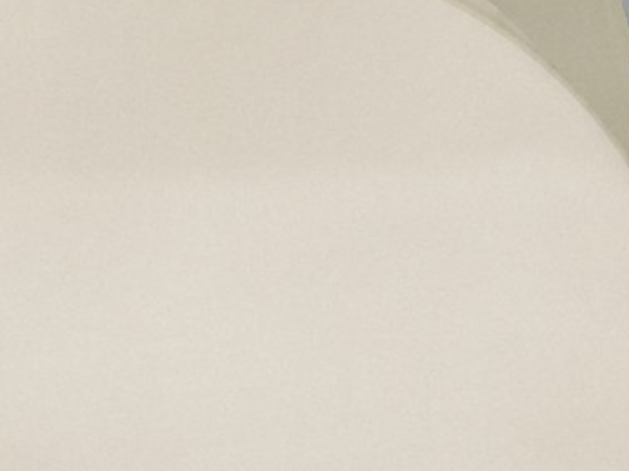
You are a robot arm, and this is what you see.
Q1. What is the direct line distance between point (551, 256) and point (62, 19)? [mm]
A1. Approx. 54 millimeters.

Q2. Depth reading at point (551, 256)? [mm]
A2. Approx. 149 millimeters.

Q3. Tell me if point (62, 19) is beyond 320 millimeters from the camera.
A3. No.

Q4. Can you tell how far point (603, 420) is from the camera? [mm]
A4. Approx. 156 millimeters.

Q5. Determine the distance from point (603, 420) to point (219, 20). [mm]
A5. Approx. 58 millimeters.

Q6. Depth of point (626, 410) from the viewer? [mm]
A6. Approx. 156 millimeters.

